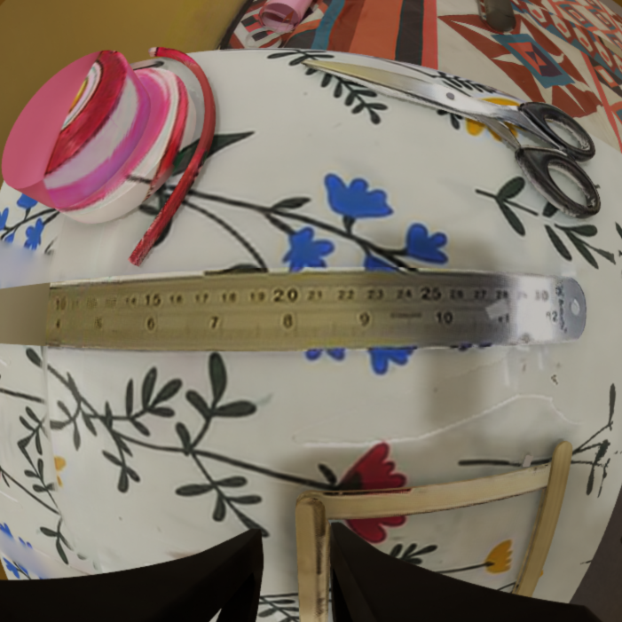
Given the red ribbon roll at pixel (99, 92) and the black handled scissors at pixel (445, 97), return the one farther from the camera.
The black handled scissors
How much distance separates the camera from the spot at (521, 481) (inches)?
3.8 in
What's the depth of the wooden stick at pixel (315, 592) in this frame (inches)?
3.6 in
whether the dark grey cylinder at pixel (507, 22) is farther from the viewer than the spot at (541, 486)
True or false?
True
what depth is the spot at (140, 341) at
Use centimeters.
10.7 cm
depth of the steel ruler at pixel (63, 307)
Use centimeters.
10.9 cm
